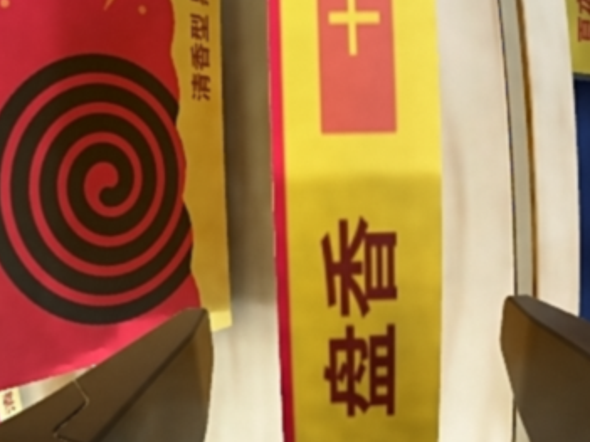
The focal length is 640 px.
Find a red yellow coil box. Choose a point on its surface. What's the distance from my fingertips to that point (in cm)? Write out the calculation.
Where the fingertips would meet: pixel (358, 331), depth ~ 11.3 cm
Red yellow coil box: pixel (367, 316), depth ~ 8.7 cm
Forward = object depth - fingertip depth = 8.7 - 11.3 = -2.6 cm
Right of the fingertips ~ -0.1 cm
Down from the fingertips ~ -0.5 cm
Straight-line distance = sqrt(forward**2 + right**2 + down**2) = sqrt((-2.6)**2 + (-0.1)**2 + (-0.5)**2) = 2.6 cm
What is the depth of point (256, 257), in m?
0.223
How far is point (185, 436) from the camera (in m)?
0.091
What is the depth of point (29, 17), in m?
0.145
